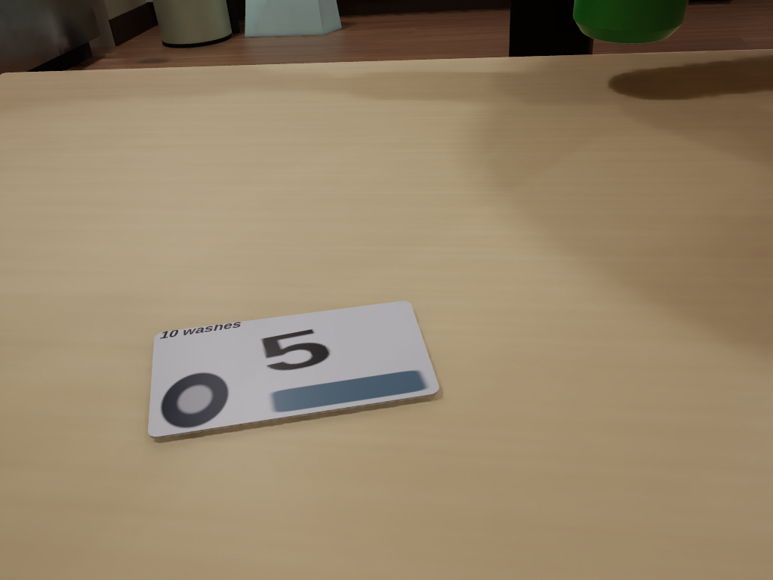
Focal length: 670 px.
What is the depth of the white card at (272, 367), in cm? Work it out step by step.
Real span: about 8.3 cm
Endpoints: (151, 386), (424, 344)
Span in the image = sqrt((424 - 151)^2 + (386 - 344)^2) = 276 px
Distance = focal length * real span / span in the image = 670 * 8.3 / 276 = 20.1 cm
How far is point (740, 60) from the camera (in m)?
0.446
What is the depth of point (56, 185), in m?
0.345
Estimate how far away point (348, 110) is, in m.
0.414
